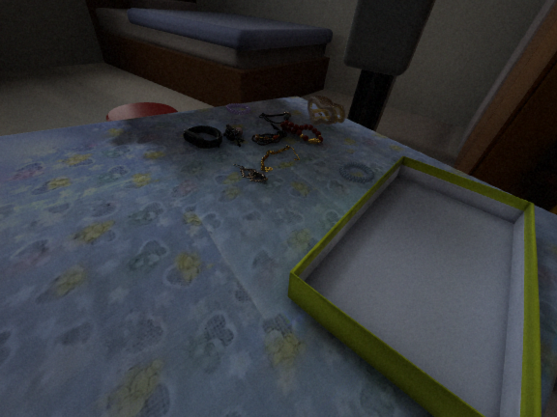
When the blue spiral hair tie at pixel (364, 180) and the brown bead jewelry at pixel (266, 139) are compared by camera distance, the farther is the brown bead jewelry.
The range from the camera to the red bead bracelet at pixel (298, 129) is 0.45m.
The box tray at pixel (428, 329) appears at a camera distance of 0.20m.
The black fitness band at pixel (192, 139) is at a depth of 0.38m.
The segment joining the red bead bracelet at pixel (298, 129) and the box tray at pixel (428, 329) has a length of 0.36m.
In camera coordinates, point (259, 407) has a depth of 0.15m.
